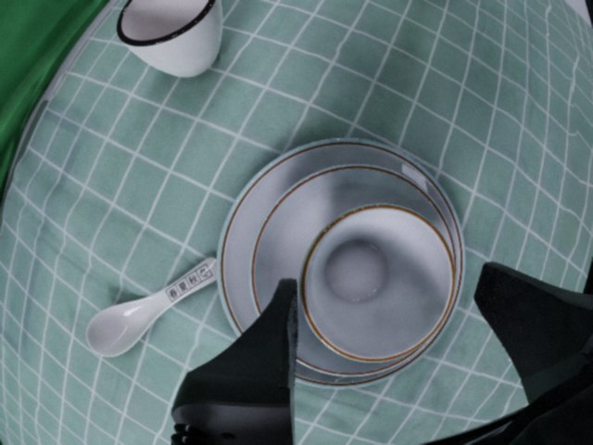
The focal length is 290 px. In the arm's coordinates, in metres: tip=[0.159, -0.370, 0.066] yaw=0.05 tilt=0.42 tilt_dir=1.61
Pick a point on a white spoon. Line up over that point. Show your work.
White spoon: pixel (126, 319)
Where the gripper would land: (362, 271)
Gap right in the image ≈ -0.186 m
Gap up in the image ≈ -0.041 m
Image right, in the arm's axes = (cos(yaw), sin(yaw)) = (cos(0.05), sin(0.05)) = (0.999, 0.050)
Image up, in the arm's axes = (-sin(yaw), cos(yaw)) = (-0.050, 0.999)
Move = gap right * image right + gap up * image up = -0.186 * (0.999, 0.050) + (-0.041) * (-0.050, 0.999) = (-0.184, -0.050) m
New position = tip + move = (0.159, -0.370) + (-0.184, -0.050) = (-0.025, -0.420) m
Length of the move = sqrt((-0.184)^2 + (-0.050)^2) = 0.191 m
Lined up before the move (within 0.02 m)? 0.191 >= 0.02, so no
